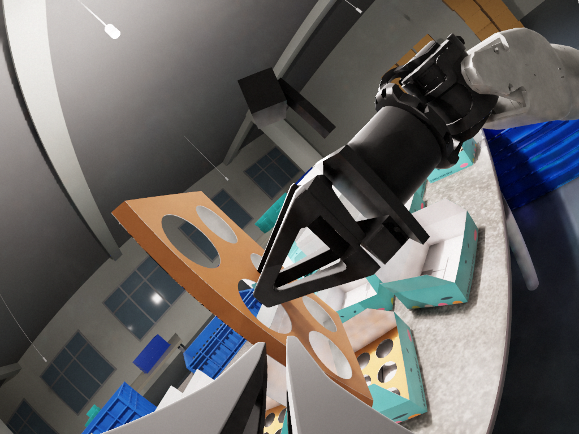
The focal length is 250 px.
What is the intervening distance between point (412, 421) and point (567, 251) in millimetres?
1060

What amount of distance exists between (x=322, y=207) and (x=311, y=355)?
0.280ft

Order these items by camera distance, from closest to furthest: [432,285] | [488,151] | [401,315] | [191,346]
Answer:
[432,285]
[401,315]
[488,151]
[191,346]

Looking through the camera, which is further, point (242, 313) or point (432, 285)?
point (432, 285)

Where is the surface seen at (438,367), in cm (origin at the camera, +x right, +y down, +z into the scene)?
(24.0, 24.3, 30.1)

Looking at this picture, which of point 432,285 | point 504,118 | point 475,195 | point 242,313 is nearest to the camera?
point 242,313

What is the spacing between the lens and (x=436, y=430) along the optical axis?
21.1 centimetres

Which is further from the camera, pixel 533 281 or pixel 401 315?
pixel 533 281

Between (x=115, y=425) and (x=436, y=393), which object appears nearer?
(x=436, y=393)

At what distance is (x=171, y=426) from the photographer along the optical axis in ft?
0.078

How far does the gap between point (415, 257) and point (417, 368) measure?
0.906 ft

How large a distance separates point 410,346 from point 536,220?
1178mm

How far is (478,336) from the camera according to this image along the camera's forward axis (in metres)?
0.282

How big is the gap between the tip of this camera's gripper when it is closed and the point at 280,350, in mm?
45

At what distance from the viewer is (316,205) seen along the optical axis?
132 millimetres

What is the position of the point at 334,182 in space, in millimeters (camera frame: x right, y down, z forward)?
(35, -27, 193)

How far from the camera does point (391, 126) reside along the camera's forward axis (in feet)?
0.449

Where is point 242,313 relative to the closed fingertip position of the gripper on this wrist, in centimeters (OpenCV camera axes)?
(-1.9, 0.2, 4.0)

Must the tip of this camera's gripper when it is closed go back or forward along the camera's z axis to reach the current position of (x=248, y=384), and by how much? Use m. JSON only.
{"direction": "back", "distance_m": 0.032}

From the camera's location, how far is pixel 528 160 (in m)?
0.833

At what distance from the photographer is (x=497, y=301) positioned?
0.964 ft

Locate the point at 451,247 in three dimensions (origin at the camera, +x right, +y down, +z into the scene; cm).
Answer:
(37.9, 7.1, 49.8)

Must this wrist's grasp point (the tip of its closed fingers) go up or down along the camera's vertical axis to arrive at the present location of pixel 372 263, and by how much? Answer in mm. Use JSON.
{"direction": "up", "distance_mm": 19}

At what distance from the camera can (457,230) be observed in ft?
1.620

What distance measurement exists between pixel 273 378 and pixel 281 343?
26.2 centimetres

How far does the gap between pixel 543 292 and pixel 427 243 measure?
71.1cm

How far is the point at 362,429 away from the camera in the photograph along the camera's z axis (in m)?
0.022
